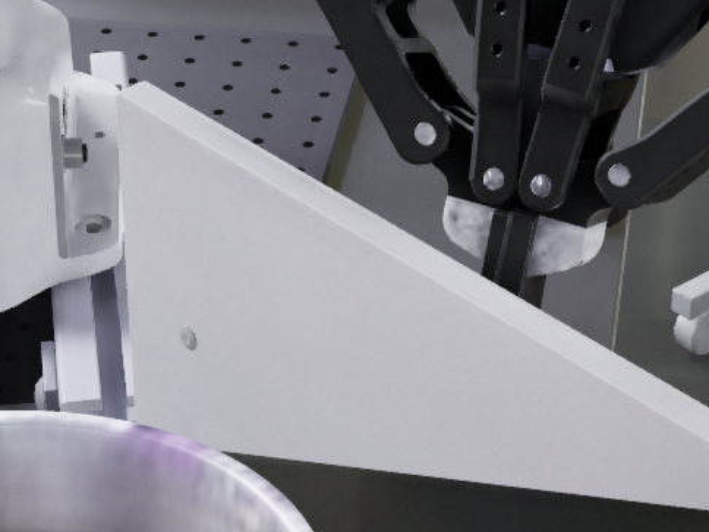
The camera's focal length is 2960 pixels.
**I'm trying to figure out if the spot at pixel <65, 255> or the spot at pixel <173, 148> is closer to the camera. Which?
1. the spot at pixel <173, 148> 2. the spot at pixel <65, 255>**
1.

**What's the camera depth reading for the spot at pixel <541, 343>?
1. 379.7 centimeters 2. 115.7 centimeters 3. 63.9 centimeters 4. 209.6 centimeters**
3.

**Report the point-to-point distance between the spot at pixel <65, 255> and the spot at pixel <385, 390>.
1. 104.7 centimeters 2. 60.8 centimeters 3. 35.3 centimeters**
2.

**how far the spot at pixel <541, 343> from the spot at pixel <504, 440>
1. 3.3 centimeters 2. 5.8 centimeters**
1.

